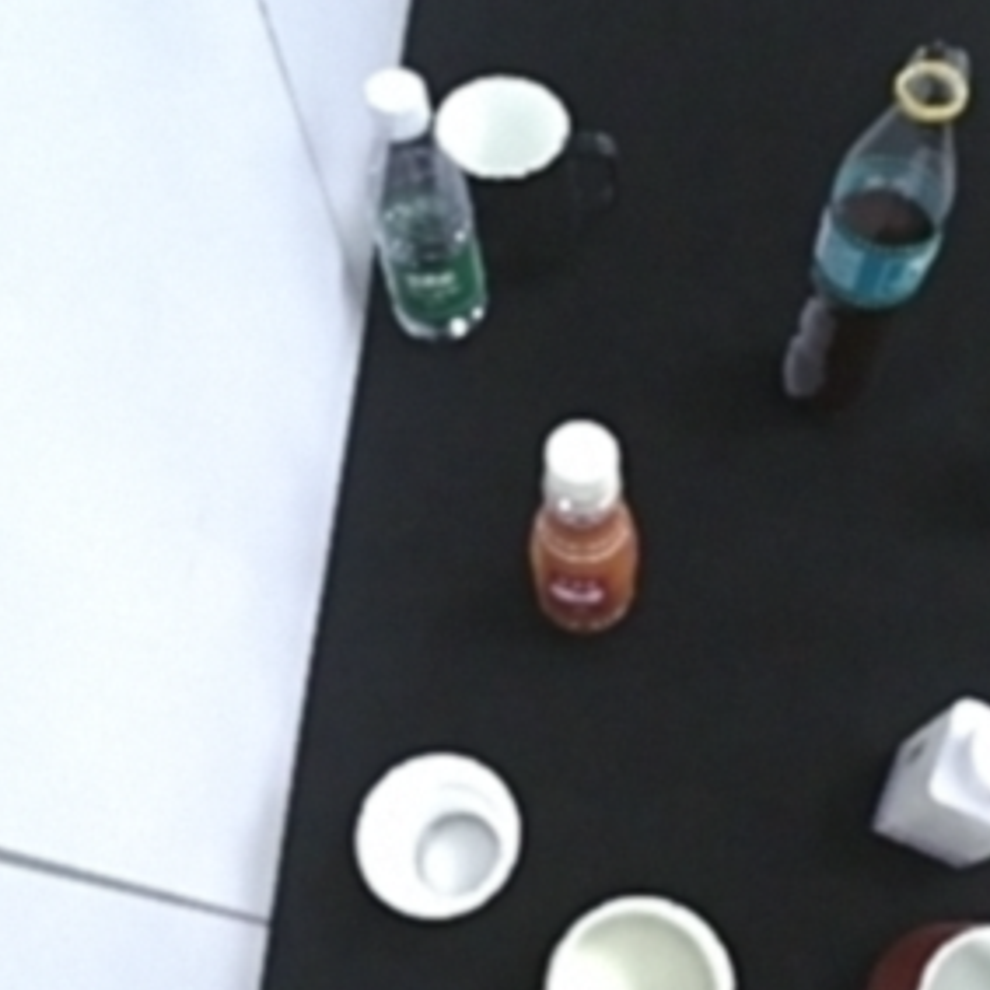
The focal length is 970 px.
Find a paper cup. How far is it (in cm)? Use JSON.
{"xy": [446, 865], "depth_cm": 53.4}
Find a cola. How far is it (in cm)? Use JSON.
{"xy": [893, 159], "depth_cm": 46.8}
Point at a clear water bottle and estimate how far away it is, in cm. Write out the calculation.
Pixel: (418, 250)
Edge pixels: (392, 70), (446, 342)
Apparent span = √((446 − 392)² + (342 − 70)²) = 277 px
Actual span ≈ 16.9 cm
Distance from the camera = focal length × actual span / apparent span = 970 × 16.9 / 277 = 59.2 cm
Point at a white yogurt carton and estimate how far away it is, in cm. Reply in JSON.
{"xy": [953, 809], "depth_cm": 46.8}
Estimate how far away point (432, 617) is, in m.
0.60
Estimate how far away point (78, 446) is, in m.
0.33
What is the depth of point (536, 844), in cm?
55.0
